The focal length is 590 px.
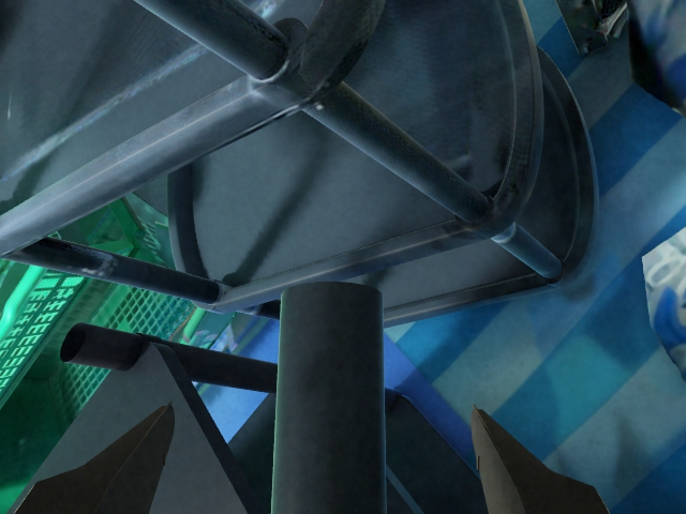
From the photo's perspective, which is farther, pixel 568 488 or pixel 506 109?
pixel 506 109

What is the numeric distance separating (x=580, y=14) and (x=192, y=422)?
0.606 m

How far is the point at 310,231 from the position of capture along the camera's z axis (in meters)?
0.588

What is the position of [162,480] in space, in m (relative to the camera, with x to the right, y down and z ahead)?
(-0.119, 0.147, 0.385)

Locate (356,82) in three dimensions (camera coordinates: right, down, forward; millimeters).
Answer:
(14, -177, 596)

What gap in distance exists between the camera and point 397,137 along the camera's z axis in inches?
13.80

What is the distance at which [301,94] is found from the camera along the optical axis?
0.927 feet

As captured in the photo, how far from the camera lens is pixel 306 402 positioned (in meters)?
0.134

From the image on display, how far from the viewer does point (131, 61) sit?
0.383m

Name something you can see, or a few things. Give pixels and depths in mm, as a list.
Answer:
- dark grey tube (331, 423): 131 mm

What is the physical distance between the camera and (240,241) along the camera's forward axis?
25.27 inches

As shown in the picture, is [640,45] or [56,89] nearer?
[56,89]

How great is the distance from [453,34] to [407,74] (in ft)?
0.178

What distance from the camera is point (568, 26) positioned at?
27.07 inches

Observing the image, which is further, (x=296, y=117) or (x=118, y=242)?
(x=118, y=242)

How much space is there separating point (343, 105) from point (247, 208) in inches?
14.03

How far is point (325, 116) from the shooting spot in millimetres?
308

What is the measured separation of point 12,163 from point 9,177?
11 millimetres
